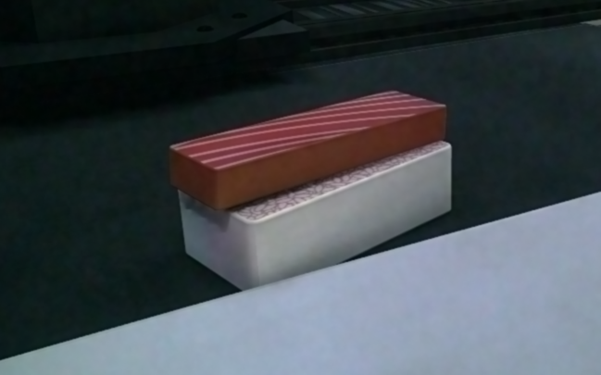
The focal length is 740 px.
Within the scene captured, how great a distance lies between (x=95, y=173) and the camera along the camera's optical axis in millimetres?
270

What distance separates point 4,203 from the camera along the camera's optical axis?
252 millimetres

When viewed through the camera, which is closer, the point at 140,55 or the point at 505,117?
the point at 505,117

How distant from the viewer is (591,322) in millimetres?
154

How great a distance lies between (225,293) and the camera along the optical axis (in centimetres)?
18.9

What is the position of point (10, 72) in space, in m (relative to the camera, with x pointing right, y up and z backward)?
(-0.111, 0.045, -0.303)

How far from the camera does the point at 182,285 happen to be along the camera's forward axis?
0.637ft

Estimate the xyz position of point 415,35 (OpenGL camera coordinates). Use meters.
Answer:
(0.067, 0.090, -0.428)

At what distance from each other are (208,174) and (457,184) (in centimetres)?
9.5

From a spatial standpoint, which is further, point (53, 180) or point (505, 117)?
point (505, 117)

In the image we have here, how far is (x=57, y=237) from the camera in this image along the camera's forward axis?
225 millimetres

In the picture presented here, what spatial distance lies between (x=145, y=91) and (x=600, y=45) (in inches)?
9.87

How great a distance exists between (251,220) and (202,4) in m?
0.242

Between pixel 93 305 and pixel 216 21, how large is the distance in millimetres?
218

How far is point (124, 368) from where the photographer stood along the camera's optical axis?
155mm

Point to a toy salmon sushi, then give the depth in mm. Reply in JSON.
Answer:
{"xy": [276, 164], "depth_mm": 182}

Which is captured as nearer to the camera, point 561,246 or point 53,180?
point 561,246

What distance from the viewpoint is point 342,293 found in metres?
0.174
